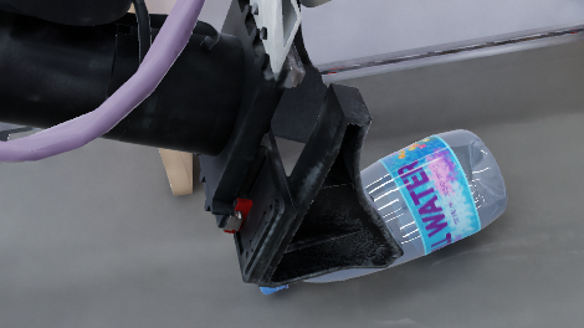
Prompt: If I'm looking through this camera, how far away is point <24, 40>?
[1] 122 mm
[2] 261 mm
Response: [2]

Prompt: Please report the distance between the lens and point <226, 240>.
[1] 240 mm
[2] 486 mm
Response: [2]

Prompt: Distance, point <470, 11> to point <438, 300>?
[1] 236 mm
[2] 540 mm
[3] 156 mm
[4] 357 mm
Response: [4]

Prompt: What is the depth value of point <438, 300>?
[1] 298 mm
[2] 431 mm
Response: [2]

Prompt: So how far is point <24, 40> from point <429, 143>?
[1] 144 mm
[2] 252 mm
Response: [2]

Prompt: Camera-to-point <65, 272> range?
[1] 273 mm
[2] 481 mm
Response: [2]

